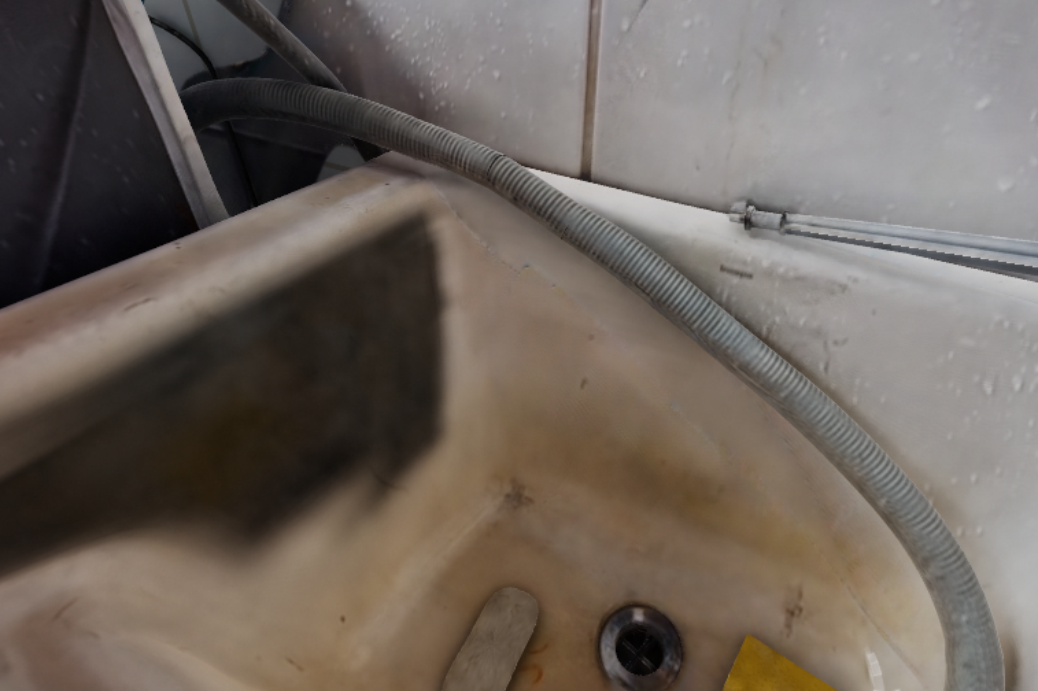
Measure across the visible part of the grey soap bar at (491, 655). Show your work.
Real size ~ 4.0 cm
Edge pixels: (465, 642), (515, 667)
Size in the image = sqrt((515 - 465)**2 + (667 - 642)**2) = 56 px
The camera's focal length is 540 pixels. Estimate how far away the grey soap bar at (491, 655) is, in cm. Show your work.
Distance from the camera = focal length * real size / size in the image = 540 * 4.0 / 56 = 38.6 cm
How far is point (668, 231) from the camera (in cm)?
32.5
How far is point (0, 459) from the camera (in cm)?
19.9
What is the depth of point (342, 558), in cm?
36.5
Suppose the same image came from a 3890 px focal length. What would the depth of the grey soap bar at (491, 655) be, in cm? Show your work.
Distance from the camera = focal length * real size / size in the image = 3890 * 4.0 / 56 = 277.9 cm
